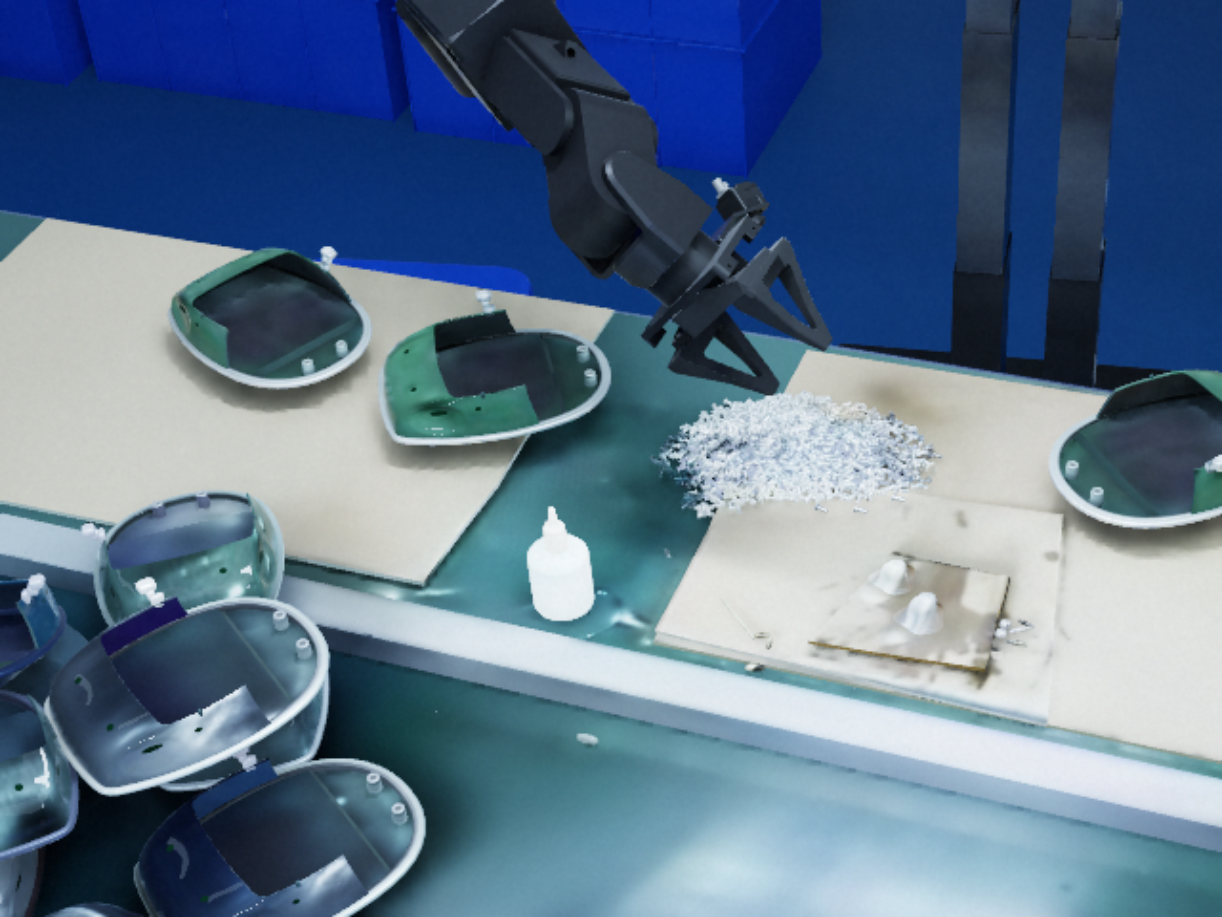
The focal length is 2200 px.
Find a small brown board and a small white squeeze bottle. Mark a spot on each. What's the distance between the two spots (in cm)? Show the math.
Small brown board: at (963, 627), depth ≈ 157.5 cm
Small white squeeze bottle: at (568, 581), depth ≈ 160.6 cm
Offset across the image ≈ 28.5 cm
Depth offset = 160.6 - 157.5 = 3.1 cm
Distance = sqrt(offset across the image^2 + depth offset^2) = sqrt(28.5^2 + 3.1^2) = 28.7 cm
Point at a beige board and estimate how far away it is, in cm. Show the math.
Pixel: (806, 558)
Edge pixels: (703, 539), (1053, 620)
Size in the image = sqrt((1053 - 703)^2 + (620 - 539)^2) = 359 px
Physical size ≈ 27.1 cm
Depth = focal length * physical size / size in the image = 2200 * 27.1 / 359 = 166.1 cm
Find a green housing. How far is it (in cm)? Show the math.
Pixel: (226, 308)
Edge pixels: (200, 360), (343, 286)
Size in the image = sqrt((343 - 200)^2 + (360 - 286)^2) = 161 px
Physical size ≈ 14.1 cm
Depth = focal length * physical size / size in the image = 2200 * 14.1 / 161 = 192.7 cm
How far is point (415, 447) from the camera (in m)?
1.796
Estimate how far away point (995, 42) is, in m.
2.027
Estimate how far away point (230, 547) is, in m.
1.606
